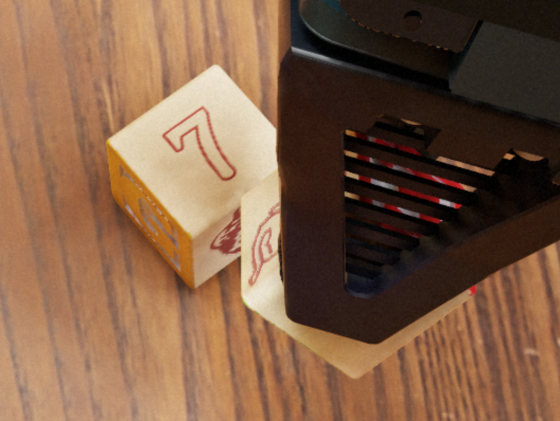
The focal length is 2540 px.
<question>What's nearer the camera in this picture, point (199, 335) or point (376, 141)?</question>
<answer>Point (376, 141).</answer>
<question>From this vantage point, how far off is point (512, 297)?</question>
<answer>55.5 cm.</answer>
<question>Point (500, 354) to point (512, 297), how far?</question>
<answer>1.4 cm.</answer>
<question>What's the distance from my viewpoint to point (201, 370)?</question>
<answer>54.7 cm.</answer>
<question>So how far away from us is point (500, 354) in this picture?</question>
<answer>54.9 cm.</answer>
